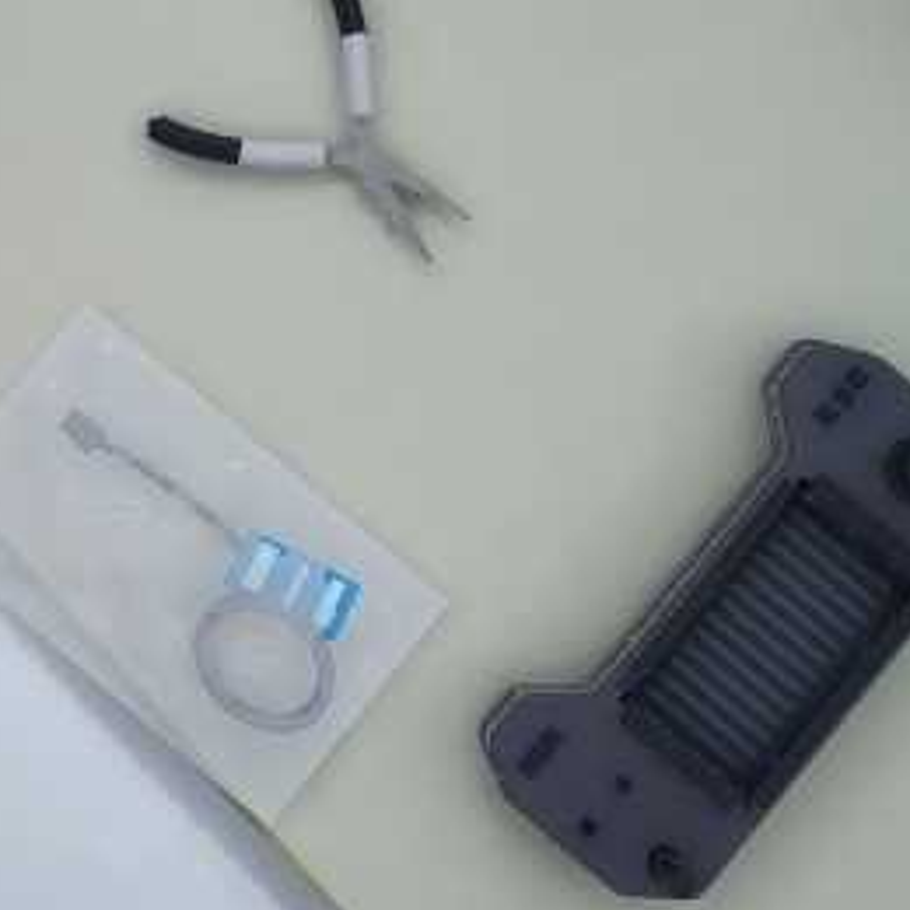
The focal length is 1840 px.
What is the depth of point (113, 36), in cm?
73.3
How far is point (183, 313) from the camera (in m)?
0.72
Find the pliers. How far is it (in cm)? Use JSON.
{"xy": [236, 148], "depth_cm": 71.8}
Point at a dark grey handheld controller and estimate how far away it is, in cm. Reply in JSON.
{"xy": [582, 761], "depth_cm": 67.6}
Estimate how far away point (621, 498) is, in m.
0.72
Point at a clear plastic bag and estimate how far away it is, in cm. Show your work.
Pixel: (117, 530)
Edges: (87, 671), (269, 453)
Size in pixels = √((269 − 87)² + (671 − 453)²) = 284 px
Physical size ≈ 11.0 cm
Distance from the camera = focal length × physical size / size in pixels = 1840 × 11.0 / 284 = 71.3 cm
